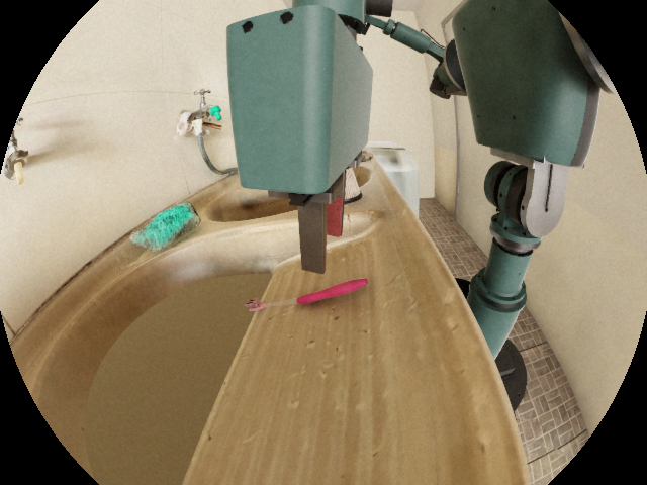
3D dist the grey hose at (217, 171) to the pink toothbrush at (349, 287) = 67.3 centimetres
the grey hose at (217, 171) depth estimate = 69.3 centimetres
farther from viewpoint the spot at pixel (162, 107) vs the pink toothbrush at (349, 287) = The spot at pixel (162, 107)
